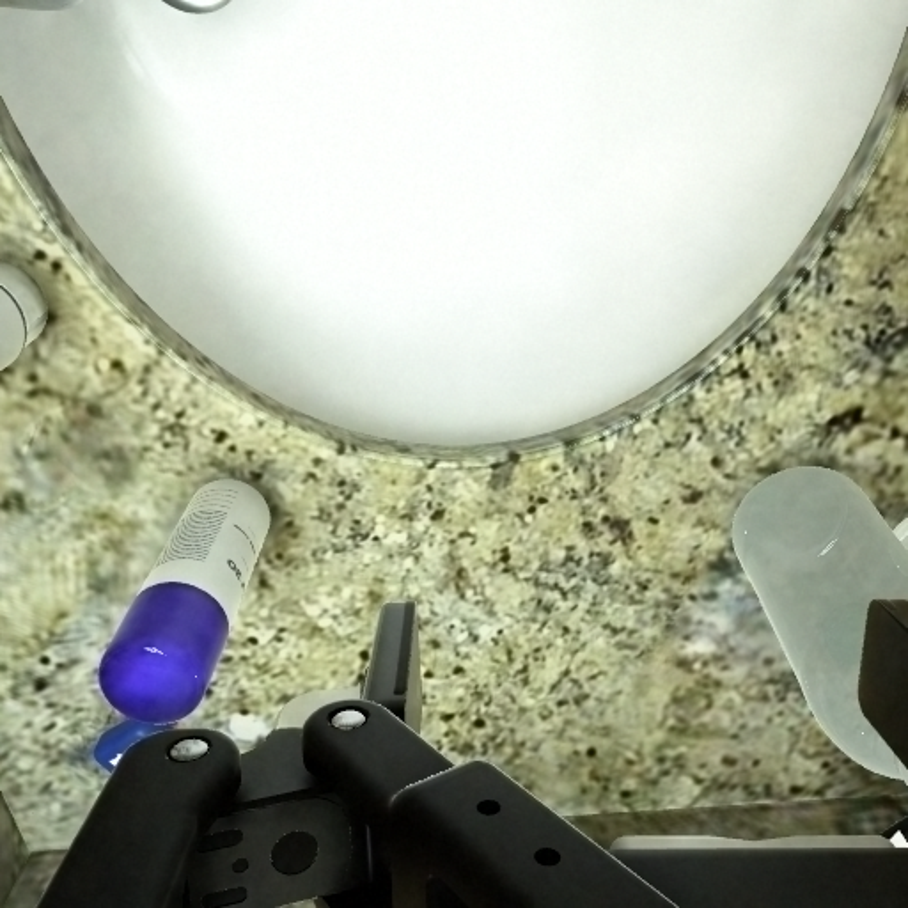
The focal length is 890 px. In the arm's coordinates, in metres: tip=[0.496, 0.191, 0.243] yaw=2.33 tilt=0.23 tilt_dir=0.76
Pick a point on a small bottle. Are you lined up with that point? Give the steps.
Small bottle: at (222, 532)
Spot straight below the gripper: (524, 218)
Offset right in the image: about -0.129 m
Offset up in the image: about -0.083 m
Image right, in the arm's axes = (cos(yaw), sin(yaw)) = (cos(2.33), sin(2.33)) = (-0.688, 0.725)
Image up, in the arm's axes = (-sin(yaw), cos(yaw)) = (-0.725, -0.688)
Move = offset right * image right + offset up * image up = -0.129 * (-0.688, 0.725) + (-0.083) * (-0.725, -0.688) = (0.149, -0.036) m
Target = tip + move = (0.496, 0.191) + (0.149, -0.036) = (0.645, 0.155) m
Length of the move = sqrt(0.149^2 + (-0.036)^2) = 0.153 m
Lined up (within 0.02 m)? 0.153 >= 0.02, so no
